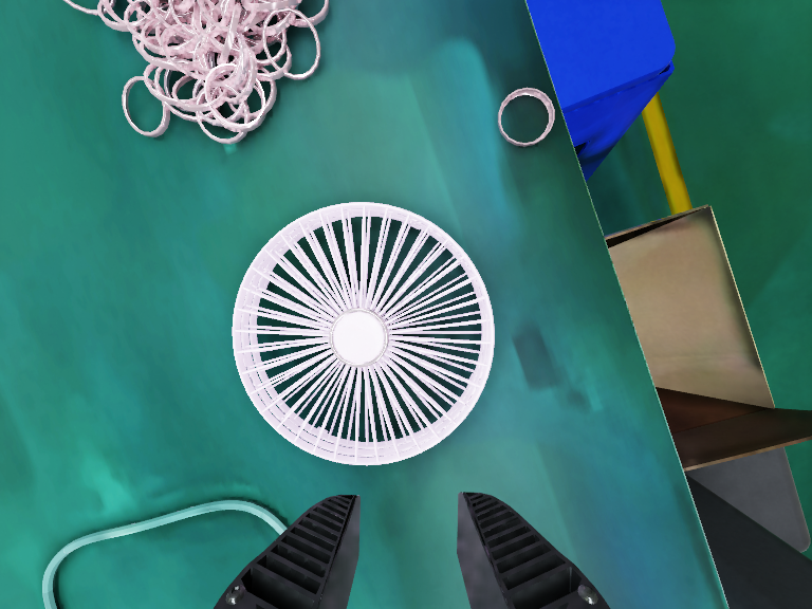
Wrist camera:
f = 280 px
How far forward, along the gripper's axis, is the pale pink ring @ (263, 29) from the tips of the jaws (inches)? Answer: 2.0 inches.
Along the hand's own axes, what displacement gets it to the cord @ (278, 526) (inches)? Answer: Left by 3.2 inches, down by 2.4 inches and forward by 2.7 inches.
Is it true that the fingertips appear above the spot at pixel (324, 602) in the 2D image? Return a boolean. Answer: True.
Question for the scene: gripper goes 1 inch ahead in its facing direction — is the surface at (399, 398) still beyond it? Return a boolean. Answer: True
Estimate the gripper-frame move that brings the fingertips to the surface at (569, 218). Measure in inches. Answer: Right by 3.7 inches, up by 5.1 inches and forward by 2.4 inches.
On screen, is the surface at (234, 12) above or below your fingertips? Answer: Above.
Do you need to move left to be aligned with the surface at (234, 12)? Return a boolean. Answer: True
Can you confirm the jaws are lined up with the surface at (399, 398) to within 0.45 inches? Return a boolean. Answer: False
